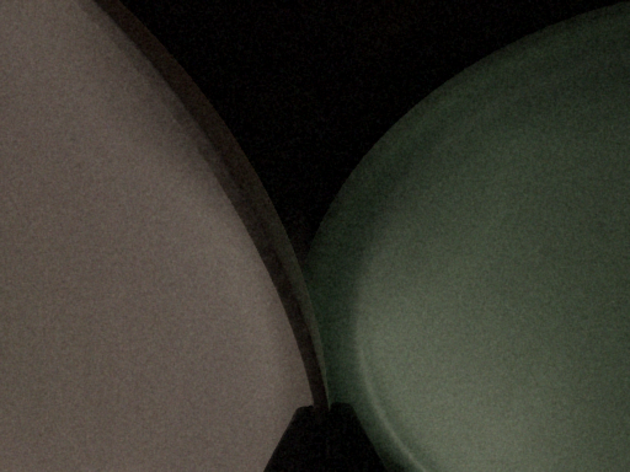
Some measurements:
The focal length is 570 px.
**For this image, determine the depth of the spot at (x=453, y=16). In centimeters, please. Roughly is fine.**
approx. 14 cm

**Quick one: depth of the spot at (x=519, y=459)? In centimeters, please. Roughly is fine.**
approx. 18 cm

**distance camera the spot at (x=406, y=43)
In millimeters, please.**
approx. 145 mm

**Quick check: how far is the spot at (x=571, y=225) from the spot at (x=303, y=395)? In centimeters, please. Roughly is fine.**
approx. 9 cm

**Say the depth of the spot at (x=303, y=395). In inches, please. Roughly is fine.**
approx. 4 in

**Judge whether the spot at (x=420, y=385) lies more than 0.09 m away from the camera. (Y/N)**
Y

